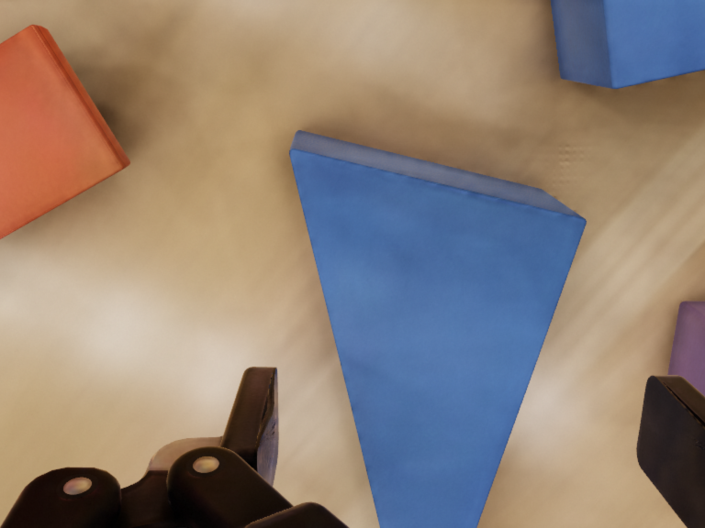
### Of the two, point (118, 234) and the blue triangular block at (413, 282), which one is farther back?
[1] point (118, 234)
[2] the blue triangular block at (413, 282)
1

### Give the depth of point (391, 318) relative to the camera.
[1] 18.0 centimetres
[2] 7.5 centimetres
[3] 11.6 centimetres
1

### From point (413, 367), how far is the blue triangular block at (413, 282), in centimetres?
2.3 centimetres

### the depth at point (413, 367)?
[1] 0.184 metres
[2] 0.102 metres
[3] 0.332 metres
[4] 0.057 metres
1

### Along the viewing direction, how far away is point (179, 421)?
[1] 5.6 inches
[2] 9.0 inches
2

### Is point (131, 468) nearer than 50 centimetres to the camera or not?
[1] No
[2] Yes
2

